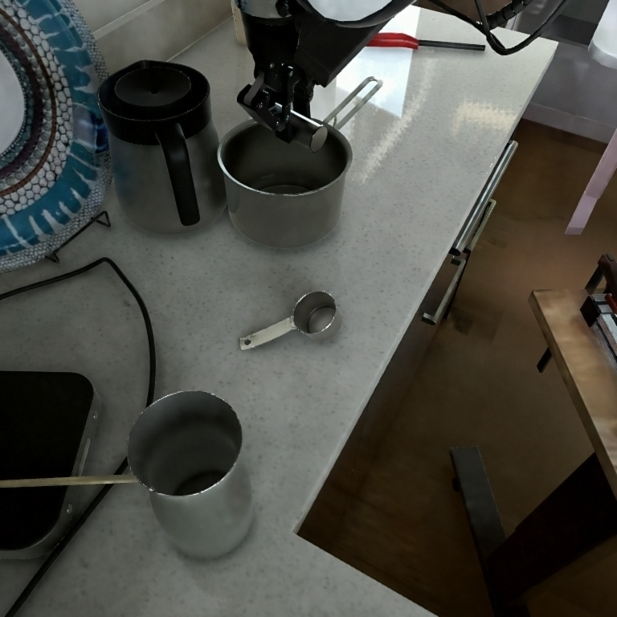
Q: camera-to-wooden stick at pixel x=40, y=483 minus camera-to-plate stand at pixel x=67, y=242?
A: -20.6 cm
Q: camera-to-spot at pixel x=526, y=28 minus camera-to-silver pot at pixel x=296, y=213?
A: 146.7 cm
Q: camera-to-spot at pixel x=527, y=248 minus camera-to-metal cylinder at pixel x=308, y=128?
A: 141.1 cm
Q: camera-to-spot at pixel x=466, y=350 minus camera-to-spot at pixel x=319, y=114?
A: 89.9 cm
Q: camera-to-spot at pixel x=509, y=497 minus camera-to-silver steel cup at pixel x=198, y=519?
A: 104.4 cm
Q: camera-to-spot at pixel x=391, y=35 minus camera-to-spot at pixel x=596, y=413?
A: 28.3 cm
